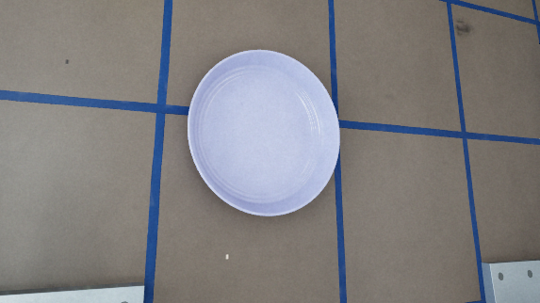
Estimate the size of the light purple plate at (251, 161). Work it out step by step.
Actual size: about 19.8 cm
Edge pixels: (263, 49), (263, 215)
Size in pixels = 215 - 49 = 166 px
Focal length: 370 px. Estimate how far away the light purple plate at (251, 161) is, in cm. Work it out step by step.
Depth = focal length * actual size / size in pixels = 370 * 19.8 / 166 = 44.1 cm
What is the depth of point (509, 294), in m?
0.545
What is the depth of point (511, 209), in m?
0.603
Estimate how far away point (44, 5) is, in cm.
41.0
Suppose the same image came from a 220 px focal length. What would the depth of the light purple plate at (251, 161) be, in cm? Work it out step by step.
Depth = focal length * actual size / size in pixels = 220 * 19.8 / 166 = 26.2 cm
